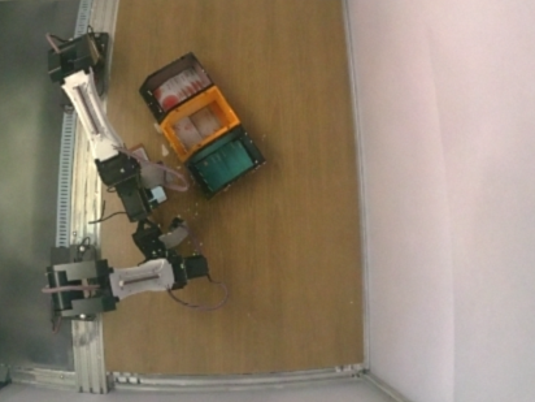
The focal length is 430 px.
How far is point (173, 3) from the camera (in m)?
1.254
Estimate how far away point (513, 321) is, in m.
0.521
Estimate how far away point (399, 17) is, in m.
0.939
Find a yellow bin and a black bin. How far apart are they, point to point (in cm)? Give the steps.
Yellow bin: pixel (211, 94), depth ~ 113.4 cm
Black bin: pixel (238, 129), depth ~ 111.6 cm
Difference in the image plane ~ 12.0 cm
Depth difference = 113.4 - 111.6 = 1.8 cm
Distance = sqrt(difference in the image plane**2 + depth difference**2) = sqrt(12.0**2 + 1.8**2) = 12.1 cm
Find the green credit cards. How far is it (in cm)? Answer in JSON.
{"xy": [227, 154], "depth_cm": 115.6}
